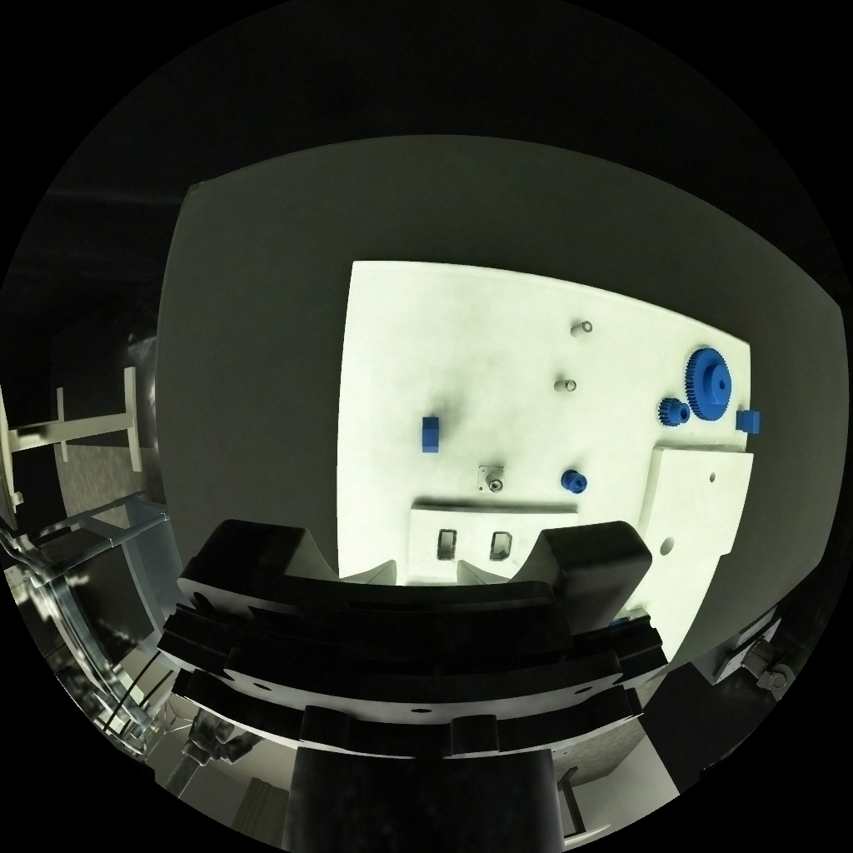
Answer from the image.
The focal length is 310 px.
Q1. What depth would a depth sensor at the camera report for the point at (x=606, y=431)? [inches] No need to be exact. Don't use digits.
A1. Eight inches

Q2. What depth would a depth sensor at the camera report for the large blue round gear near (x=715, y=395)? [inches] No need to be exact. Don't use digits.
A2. Seven inches

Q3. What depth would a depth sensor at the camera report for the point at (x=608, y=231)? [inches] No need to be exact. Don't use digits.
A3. Seven inches

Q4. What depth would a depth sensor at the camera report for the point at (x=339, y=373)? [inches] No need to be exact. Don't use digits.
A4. Eight inches

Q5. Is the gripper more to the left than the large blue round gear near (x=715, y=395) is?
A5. Yes

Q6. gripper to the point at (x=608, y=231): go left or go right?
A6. Right

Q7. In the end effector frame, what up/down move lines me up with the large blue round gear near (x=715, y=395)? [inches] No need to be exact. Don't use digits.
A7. Three inches up

